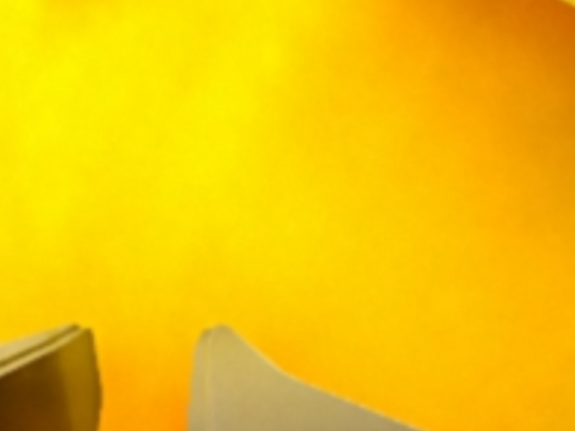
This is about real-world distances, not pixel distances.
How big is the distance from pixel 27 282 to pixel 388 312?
39 millimetres

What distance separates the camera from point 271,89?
96mm

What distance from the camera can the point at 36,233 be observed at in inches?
4.13

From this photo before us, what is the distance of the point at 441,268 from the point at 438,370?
0.045 ft

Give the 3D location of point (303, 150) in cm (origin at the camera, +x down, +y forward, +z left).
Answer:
(-0.6, 9.8, -0.2)

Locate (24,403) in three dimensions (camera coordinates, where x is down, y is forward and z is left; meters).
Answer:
(0.014, 0.073, 0.020)

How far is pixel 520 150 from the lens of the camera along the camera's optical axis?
10.0 centimetres

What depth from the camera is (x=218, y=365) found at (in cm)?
7.0

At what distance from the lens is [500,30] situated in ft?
0.308

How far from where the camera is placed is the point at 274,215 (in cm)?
10.1

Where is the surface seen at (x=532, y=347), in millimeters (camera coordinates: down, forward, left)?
(15, 113, -28)

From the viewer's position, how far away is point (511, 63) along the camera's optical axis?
95 mm

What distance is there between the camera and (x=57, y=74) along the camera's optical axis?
9.9cm

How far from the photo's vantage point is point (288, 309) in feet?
0.346
